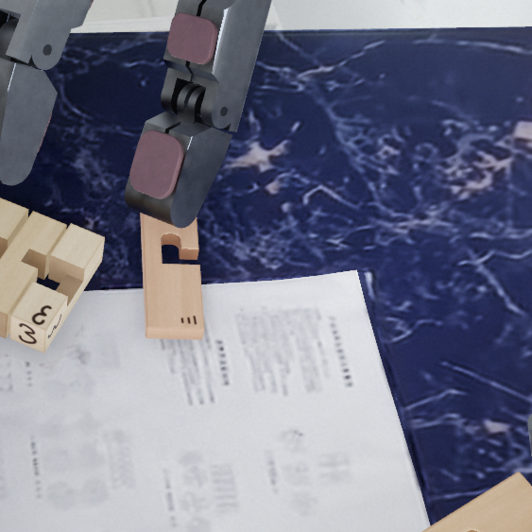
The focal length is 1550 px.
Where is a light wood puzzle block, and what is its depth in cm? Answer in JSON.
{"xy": [81, 258], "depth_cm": 75.7}
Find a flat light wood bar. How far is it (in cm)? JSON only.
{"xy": [167, 291], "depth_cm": 76.2}
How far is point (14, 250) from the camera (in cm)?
75.6
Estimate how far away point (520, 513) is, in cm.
57.6
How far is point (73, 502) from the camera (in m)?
0.697
